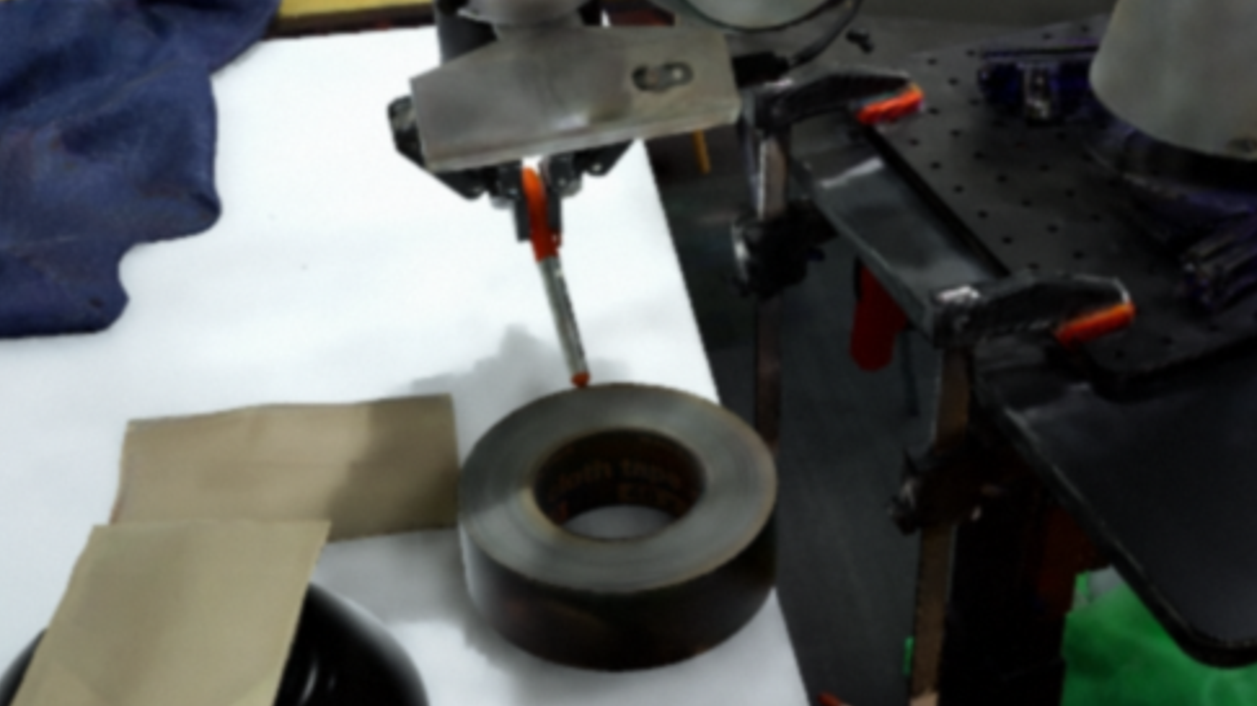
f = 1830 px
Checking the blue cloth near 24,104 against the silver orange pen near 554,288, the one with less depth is the silver orange pen.
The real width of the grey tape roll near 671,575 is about 14.2cm.
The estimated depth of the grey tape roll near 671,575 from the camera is 78.7cm.
